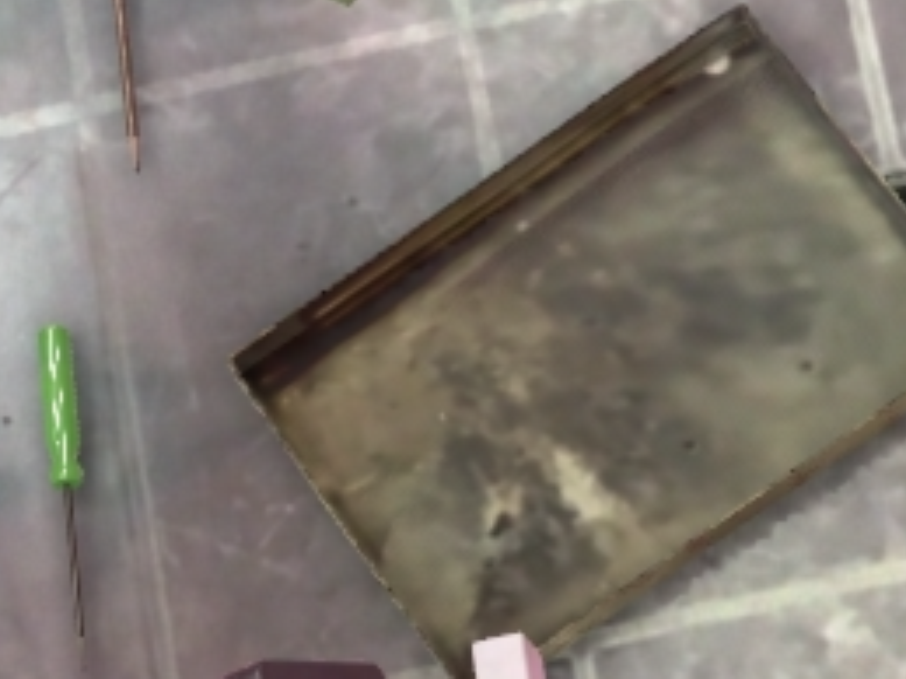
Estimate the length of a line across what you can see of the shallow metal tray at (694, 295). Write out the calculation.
Actual size: about 22.7 cm
Opposite edges: (346, 538), (877, 168)
Size in pixels = sqrt((877 - 346)^2 + (538 - 168)^2) = 647 px
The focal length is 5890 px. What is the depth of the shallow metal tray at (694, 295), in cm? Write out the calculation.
Depth = focal length * actual size / size in pixels = 5890 * 22.7 / 647 = 206.7 cm
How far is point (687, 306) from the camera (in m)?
2.065
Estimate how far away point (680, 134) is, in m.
2.093
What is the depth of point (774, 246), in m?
2.071
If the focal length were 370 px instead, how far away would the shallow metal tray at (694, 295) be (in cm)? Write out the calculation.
Depth = focal length * actual size / size in pixels = 370 * 22.7 / 647 = 13.0 cm
